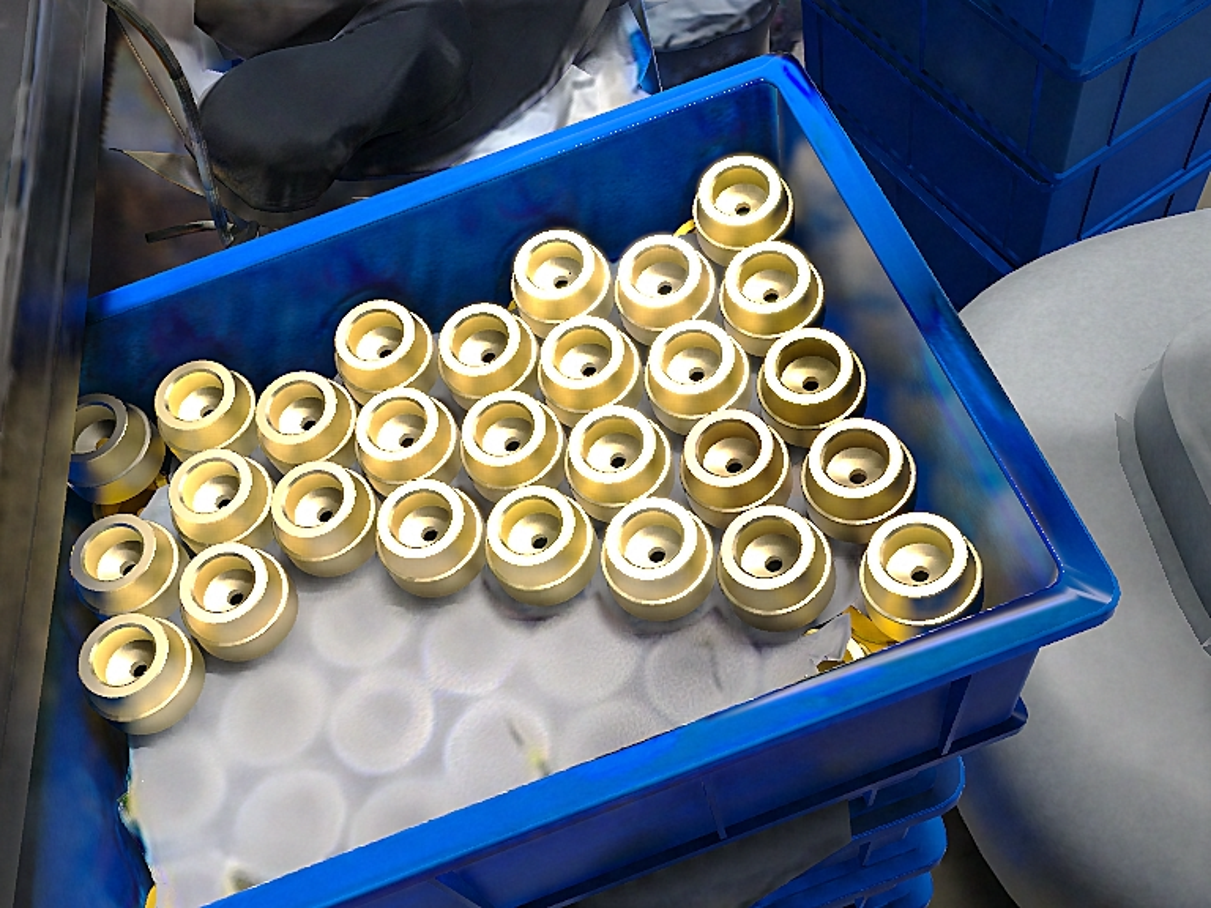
What width must the gripper clear to close on the brass ring at x=117, y=637?
~4.4 cm
